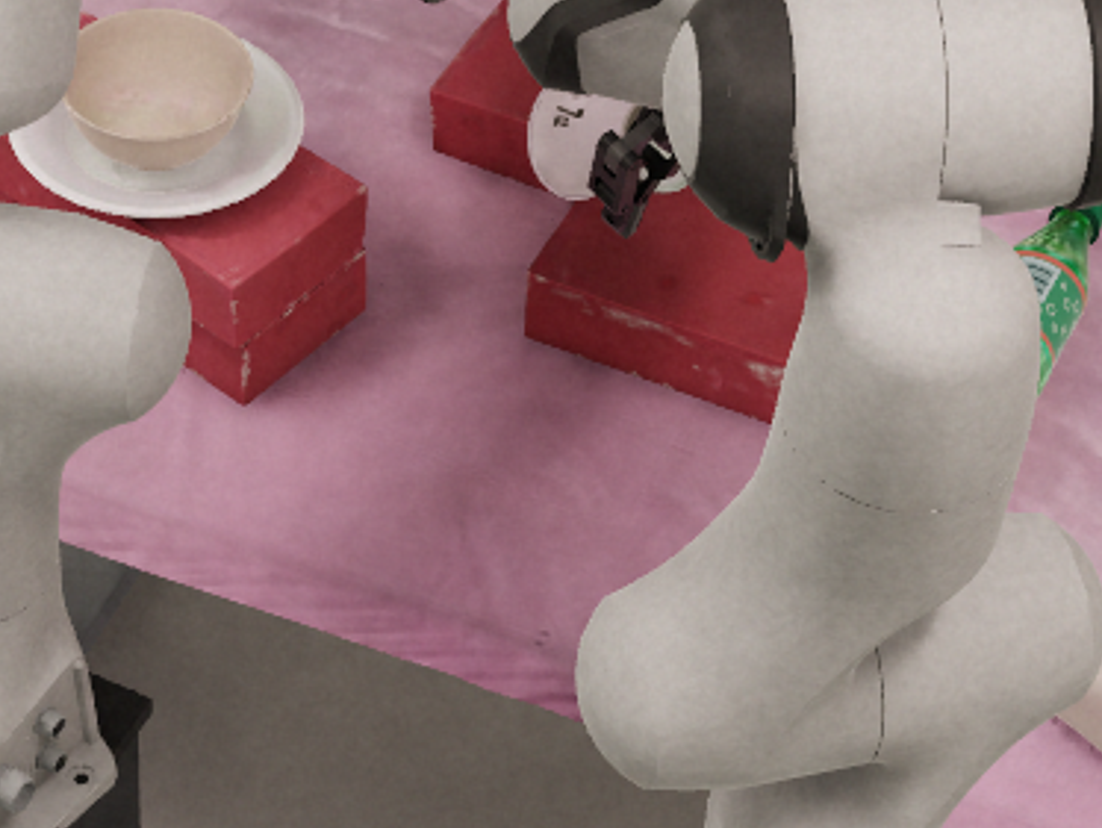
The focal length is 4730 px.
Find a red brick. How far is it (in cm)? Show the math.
Pixel: (207, 360)
Edges: (195, 374), (364, 301)
Size in the image = √((364 − 195)² + (374 − 301)²) = 184 px
Real size ≈ 11.9 cm
Depth = focal length × real size ÷ size in the image = 4730 × 11.9 ÷ 184 = 305.9 cm
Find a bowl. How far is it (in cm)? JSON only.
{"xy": [175, 89], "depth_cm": 287.3}
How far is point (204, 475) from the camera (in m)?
2.818
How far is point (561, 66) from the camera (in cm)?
240.9
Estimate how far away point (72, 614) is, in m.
3.644
